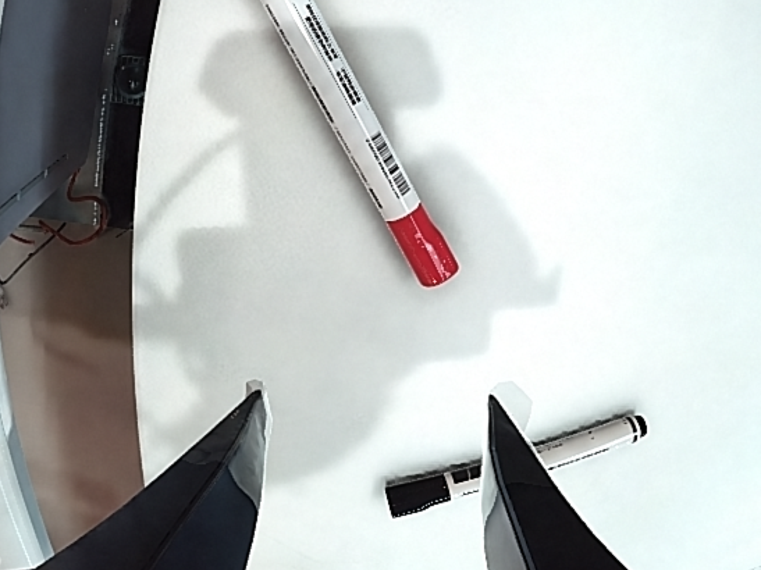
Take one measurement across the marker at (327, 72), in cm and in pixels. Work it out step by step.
Physical span ~ 1.5 cm
Edge pixels: (307, 83), (346, 62)
Apparent span = sqrt((346 - 307)**2 + (83 - 62)**2) = 44 px
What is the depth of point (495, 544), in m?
0.082
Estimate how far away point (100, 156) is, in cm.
70.5
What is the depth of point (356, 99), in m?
0.169
